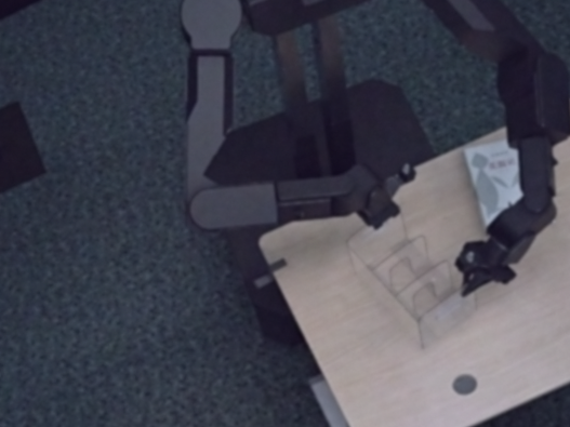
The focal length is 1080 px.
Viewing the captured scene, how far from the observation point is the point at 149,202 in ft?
10.917

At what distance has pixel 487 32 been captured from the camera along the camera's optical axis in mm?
2133

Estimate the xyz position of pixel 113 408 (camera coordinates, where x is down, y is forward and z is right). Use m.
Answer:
(0.547, 2.997, -0.483)

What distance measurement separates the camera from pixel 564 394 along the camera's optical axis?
2872mm

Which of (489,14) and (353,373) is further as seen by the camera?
(353,373)

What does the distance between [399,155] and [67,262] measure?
1.046m

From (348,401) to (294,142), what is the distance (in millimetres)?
716

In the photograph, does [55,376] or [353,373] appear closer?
[353,373]

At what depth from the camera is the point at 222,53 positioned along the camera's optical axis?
205.4cm

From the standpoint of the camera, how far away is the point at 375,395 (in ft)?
7.401

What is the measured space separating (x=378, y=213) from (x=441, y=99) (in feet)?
4.150

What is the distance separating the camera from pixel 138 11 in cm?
372.2

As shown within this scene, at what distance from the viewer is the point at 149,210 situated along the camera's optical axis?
3314 millimetres

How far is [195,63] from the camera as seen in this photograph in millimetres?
2063

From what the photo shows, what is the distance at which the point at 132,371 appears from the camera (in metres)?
3.047

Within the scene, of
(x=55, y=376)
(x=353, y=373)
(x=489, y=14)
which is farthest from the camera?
(x=55, y=376)

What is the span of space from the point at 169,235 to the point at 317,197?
4.113 feet

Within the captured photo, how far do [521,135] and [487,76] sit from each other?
1319mm

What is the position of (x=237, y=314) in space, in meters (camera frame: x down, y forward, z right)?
(0.288, 3.100, -0.136)

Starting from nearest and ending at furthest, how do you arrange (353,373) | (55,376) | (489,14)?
(489,14)
(353,373)
(55,376)

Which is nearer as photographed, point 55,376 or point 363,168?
point 363,168

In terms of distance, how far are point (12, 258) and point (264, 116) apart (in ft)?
2.963

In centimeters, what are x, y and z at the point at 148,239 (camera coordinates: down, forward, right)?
(7.8, 326.2, -41.2)
